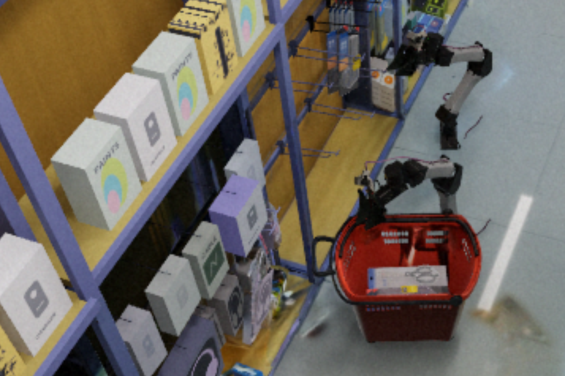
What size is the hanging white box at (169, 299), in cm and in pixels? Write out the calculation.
Real span ~ 18.7 cm
Edges: (156, 321), (189, 266)
Apparent span = sqrt((189 - 156)**2 + (321 - 266)**2) = 64 px
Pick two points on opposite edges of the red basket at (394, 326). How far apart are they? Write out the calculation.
Real span ~ 46.1 cm
Edges: (396, 213), (398, 341)
Apparent span = sqrt((398 - 396)**2 + (341 - 213)**2) = 128 px
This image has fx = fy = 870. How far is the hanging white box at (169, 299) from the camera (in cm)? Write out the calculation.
Depth = focal length * real span / apparent span = 870 * 18.7 / 64 = 254.2 cm
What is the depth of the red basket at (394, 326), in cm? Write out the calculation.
Depth = focal length * real span / apparent span = 870 * 46.1 / 128 = 313.3 cm
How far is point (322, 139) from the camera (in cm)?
382.6
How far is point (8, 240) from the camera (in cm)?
170.2
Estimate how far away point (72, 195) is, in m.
1.919
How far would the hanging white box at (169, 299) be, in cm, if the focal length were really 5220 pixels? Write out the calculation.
Depth = focal length * real span / apparent span = 5220 * 18.7 / 64 = 1525.2 cm
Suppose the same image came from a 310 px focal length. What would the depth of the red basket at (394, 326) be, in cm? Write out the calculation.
Depth = focal length * real span / apparent span = 310 * 46.1 / 128 = 111.6 cm
